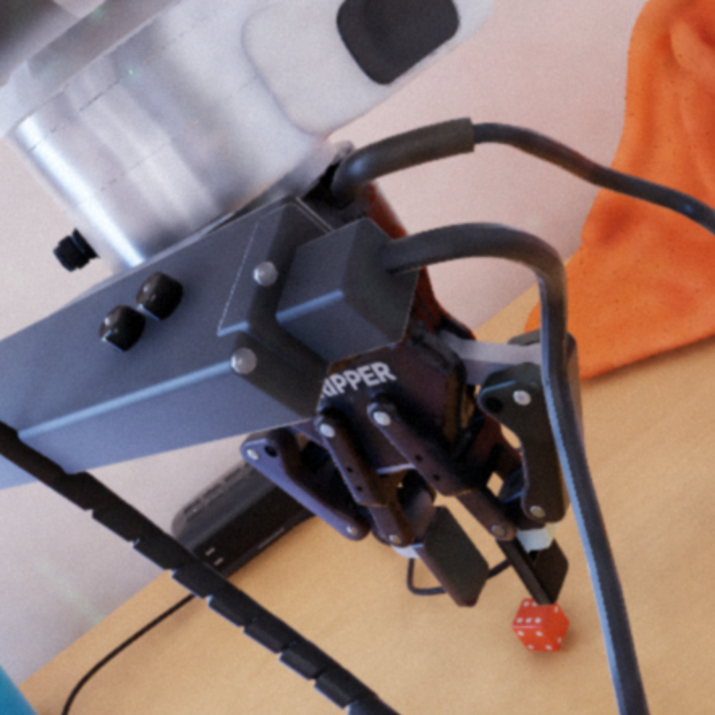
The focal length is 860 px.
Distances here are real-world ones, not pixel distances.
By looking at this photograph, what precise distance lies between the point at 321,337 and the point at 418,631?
270 mm

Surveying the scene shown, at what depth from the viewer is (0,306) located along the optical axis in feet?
1.809

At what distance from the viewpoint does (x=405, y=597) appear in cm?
40.7

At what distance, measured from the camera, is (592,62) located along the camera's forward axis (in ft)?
2.077

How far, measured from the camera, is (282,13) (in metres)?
0.215

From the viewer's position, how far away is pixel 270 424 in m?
0.156

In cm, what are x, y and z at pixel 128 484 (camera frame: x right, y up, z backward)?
(-16.1, -9.0, -60.0)

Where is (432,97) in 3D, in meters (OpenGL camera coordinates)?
(0.052, 0.178, -0.604)

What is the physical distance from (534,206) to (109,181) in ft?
1.555

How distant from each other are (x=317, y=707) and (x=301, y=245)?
0.285m

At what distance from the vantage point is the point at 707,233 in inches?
18.46

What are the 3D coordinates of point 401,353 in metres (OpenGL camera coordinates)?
(0.013, 0.001, -0.255)

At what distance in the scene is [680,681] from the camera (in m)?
0.284

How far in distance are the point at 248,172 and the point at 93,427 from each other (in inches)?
3.05

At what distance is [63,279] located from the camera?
55.9cm

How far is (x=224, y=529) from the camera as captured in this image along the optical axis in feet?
1.687
